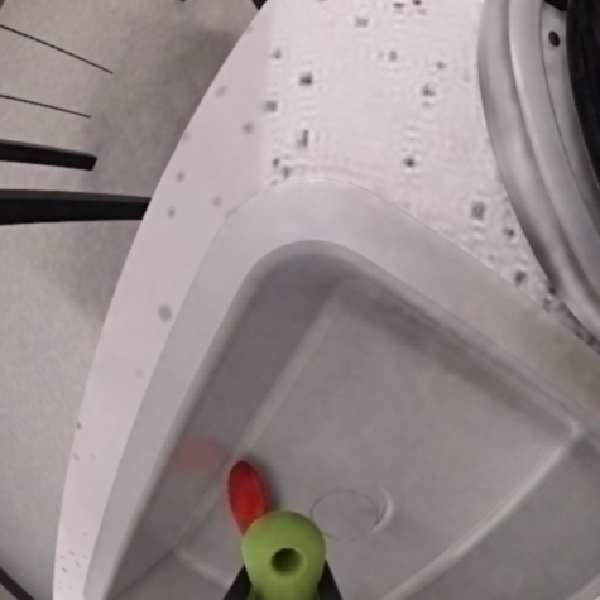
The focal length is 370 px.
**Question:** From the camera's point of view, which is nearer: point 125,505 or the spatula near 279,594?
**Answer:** the spatula near 279,594

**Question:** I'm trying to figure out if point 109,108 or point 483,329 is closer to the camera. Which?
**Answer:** point 483,329

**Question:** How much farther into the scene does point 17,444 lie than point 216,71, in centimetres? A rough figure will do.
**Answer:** approximately 39 centimetres

